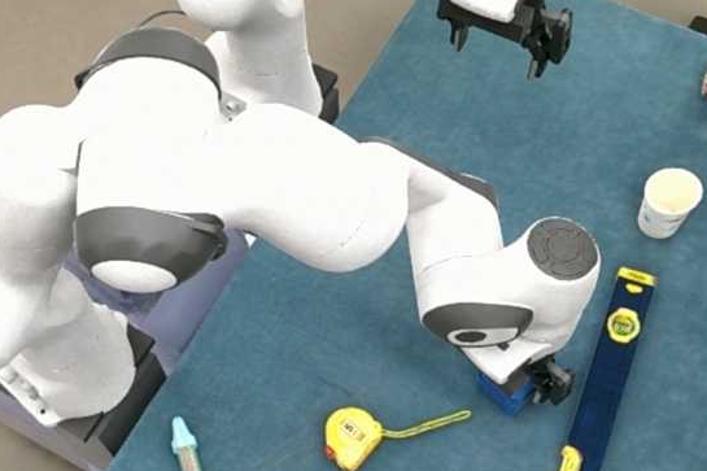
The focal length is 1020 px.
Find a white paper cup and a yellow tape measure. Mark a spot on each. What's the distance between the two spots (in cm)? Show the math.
White paper cup: pixel (676, 190), depth ≈ 137.1 cm
Yellow tape measure: pixel (353, 444), depth ≈ 129.2 cm
Offset in the image plane ≈ 55.6 cm
Depth offset = 137.1 - 129.2 = 7.9 cm
Straight-line distance = √(offset in the image plane² + depth offset²) = √(55.6² + 7.9²) = 56.2 cm
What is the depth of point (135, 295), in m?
1.559
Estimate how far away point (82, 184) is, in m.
0.793
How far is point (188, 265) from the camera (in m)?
0.788
